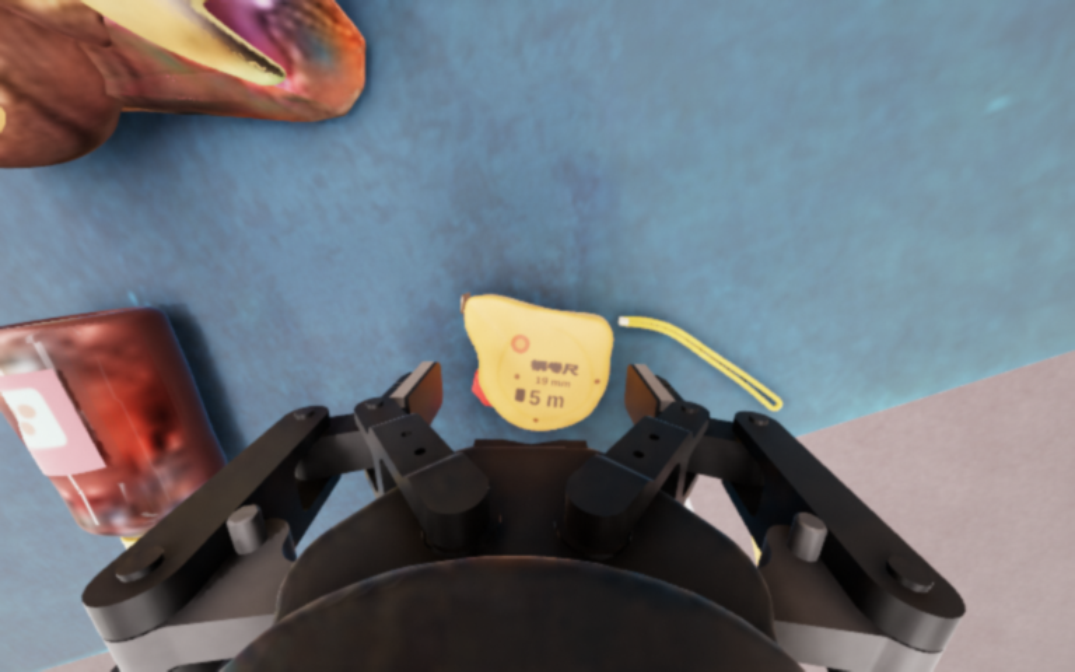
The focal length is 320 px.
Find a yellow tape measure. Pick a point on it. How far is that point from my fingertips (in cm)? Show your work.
Where the fingertips would meet: at (533, 378), depth ~ 15.6 cm
Yellow tape measure: at (527, 352), depth ~ 15.8 cm
Forward = object depth - fingertip depth = 15.8 - 15.6 = 0.2 cm
Right of the fingertips ~ -0.3 cm
Down from the fingertips ~ -1.2 cm
Distance = sqrt(forward**2 + right**2 + down**2) = sqrt(0.2**2 + (-0.3)**2 + (-1.2)**2) = 1.3 cm
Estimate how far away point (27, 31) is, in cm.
10.3
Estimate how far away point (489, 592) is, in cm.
2.6
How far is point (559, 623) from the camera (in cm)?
2.4
